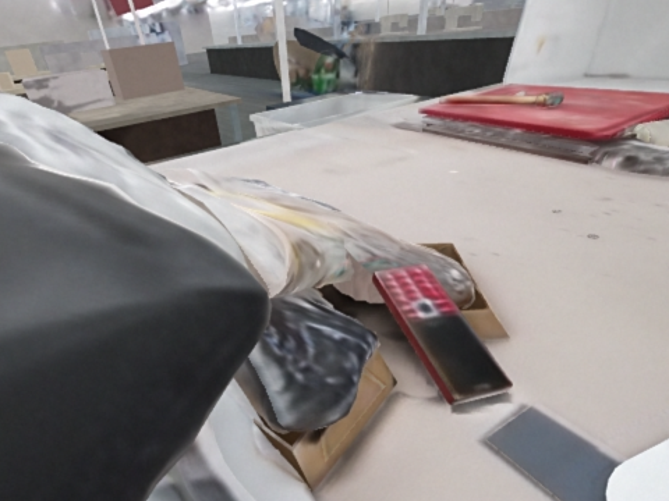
Which lies at a shorter distance from the camera: the red black rectangular block at [438, 344] or the red cutting board at [570, 114]? -> red black rectangular block
What would the red black rectangular block at [438, 344] measure tip to tip? Give it in cm. Roughly is fine. Leave out the unit. -> 14
